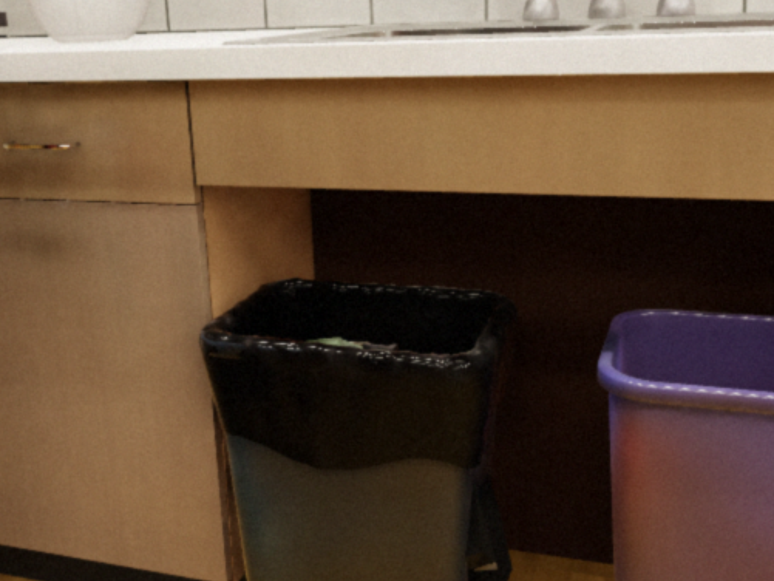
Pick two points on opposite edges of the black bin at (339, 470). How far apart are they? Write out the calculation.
True size ≈ 35.3 cm
Opposite edges: (233, 486), (494, 492)
Size in the image = √((494 − 233)² + (492 − 486)²) = 261 px
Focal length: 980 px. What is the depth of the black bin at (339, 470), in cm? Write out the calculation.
Distance from the camera = focal length × true size / size in the image = 980 × 35.3 / 261 = 132.5 cm
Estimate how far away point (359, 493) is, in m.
1.246
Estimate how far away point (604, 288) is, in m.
1.500
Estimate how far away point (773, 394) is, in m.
1.023
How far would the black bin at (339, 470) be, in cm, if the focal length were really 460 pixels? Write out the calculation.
Distance from the camera = focal length × true size / size in the image = 460 × 35.3 / 261 = 62.2 cm
